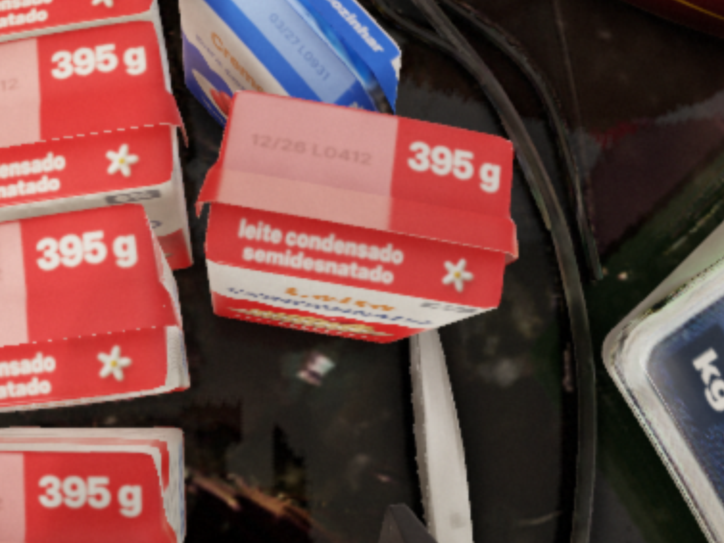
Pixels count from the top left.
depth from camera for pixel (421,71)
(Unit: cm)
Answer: approximately 29.7 centimeters
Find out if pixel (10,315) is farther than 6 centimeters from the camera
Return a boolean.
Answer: true
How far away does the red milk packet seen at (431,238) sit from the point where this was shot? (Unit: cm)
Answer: approximately 16.4 centimeters
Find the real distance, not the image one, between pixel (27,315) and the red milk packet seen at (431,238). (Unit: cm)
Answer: approximately 8.7 centimeters
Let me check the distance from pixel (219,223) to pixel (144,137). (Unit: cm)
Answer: approximately 2.5 centimeters
